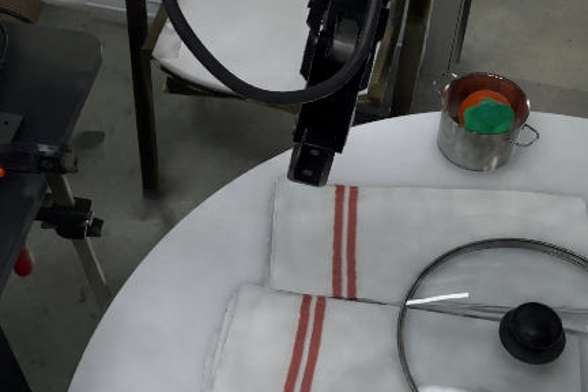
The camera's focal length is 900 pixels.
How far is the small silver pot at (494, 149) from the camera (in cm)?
101.8
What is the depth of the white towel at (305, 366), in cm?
86.0
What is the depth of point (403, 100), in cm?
162.5
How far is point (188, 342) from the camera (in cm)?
89.1
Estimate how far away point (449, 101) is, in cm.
102.5
